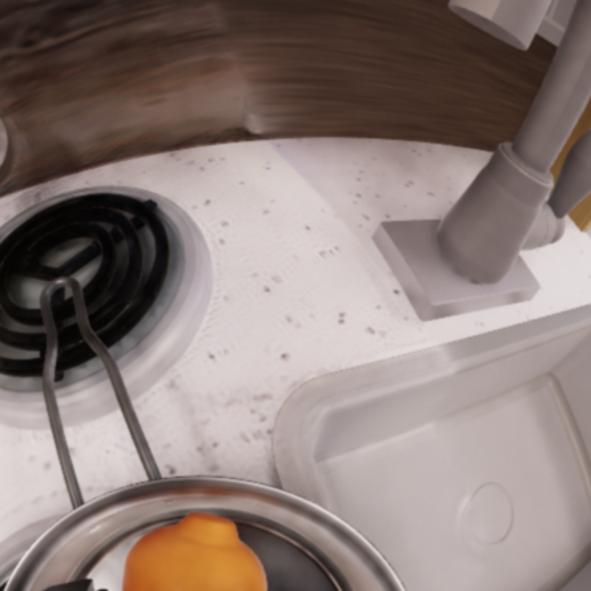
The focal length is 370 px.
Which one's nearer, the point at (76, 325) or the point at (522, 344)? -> point at (76, 325)
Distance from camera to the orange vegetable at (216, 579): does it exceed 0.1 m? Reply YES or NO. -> NO.
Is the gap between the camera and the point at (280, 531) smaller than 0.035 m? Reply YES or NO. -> NO.
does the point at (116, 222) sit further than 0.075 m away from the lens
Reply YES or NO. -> YES.
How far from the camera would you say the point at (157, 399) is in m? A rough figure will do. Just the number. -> 0.12
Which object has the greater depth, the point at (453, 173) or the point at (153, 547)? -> point at (453, 173)
